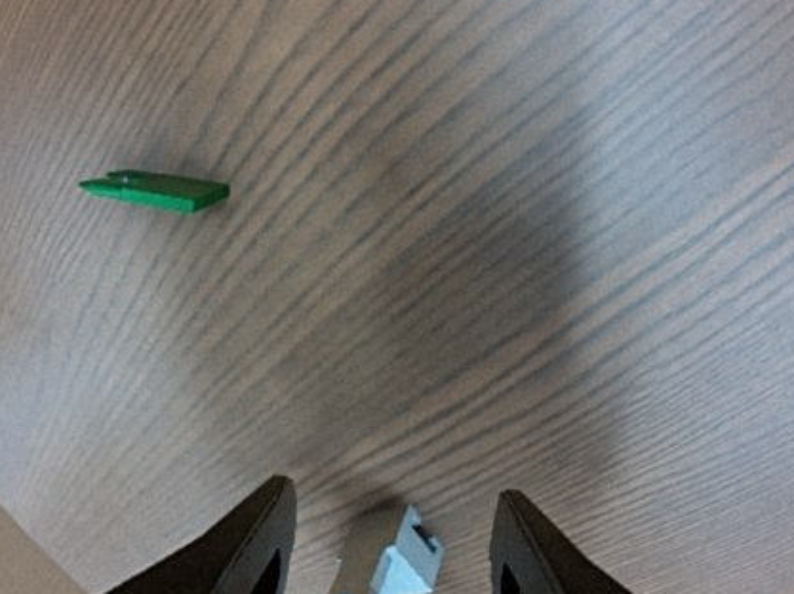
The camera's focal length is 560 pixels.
<question>From the jaws, how far left or right is the green bar @ column 197, row 191? I need it in centimeters. Reply in plain English.</question>
<answer>Roughly 6.0 centimetres left for the green bar @ column 197, row 191.</answer>
<question>I want to know the distance between the gripper fingertips and the surface at column 541, row 189. I need it in centimeters. Reply in plain English.</question>
<answer>About 9.0 centimetres straight-line.</answer>
<question>From the fingertips, how far forward (along the gripper axis) is the green bar @ column 197, row 191? I need it in centimeters. Reply in plain English.</question>
<answer>I'd say 7.9 centimetres.</answer>
<question>vertical offset of the green bar @ column 197, row 191 from the tool axis in the gripper frame? I need it in centimeters. Reply in plain English.</question>
<answer>Estimate: 4.0 centimetres up.</answer>
